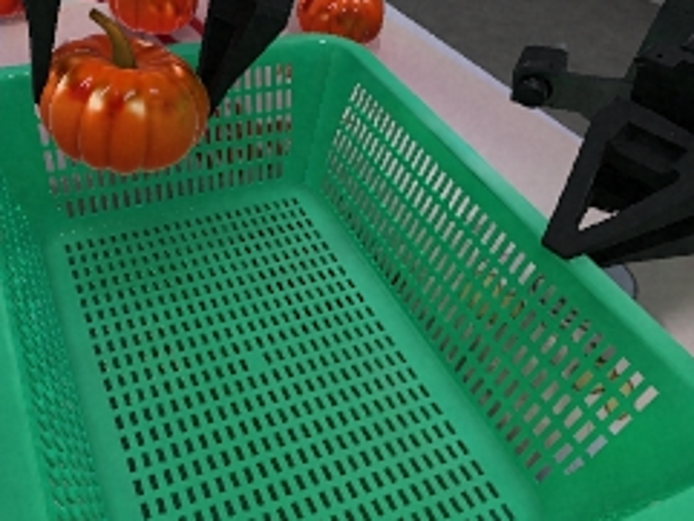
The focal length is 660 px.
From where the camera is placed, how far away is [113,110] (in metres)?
0.28

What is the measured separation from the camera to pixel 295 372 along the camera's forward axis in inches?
14.62

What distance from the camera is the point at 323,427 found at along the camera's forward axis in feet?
1.15

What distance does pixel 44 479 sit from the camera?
0.672 feet

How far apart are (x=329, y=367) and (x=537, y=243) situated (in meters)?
0.13

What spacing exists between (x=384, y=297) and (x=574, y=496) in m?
0.15

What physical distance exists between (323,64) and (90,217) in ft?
0.61

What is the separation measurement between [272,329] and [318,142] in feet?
0.49

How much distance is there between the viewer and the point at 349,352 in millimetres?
389

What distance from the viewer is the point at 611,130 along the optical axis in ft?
1.11

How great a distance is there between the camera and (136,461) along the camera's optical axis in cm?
31.5

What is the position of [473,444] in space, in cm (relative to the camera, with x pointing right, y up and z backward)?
(6.0, -9.4, -36.4)

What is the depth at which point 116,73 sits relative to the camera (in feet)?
0.95

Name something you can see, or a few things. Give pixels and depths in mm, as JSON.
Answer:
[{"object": "orange pumpkin", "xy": [142, 99], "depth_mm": 288}]

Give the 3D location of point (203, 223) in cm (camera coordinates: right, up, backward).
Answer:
(-10.3, 2.7, -44.1)
